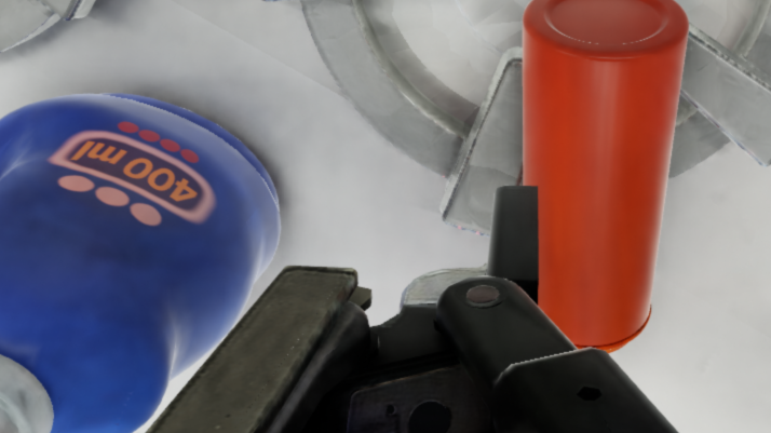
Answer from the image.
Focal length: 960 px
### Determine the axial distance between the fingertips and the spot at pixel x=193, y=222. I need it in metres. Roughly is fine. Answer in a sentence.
The approach-axis offset between the TCP and the spot at pixel x=193, y=222 is 0.04 metres.

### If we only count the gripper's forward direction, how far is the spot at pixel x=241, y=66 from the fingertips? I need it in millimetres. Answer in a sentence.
In the pointing direction, the distance still to close between the jaws and the spot at pixel x=241, y=66 is 93 millimetres.

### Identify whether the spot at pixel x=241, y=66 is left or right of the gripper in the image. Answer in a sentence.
Relative to the gripper, the spot at pixel x=241, y=66 is on the left.

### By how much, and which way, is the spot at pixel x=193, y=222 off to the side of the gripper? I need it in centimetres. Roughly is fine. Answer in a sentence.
The left/right displacement of the spot at pixel x=193, y=222 relative to the tool tip is 10 centimetres left.

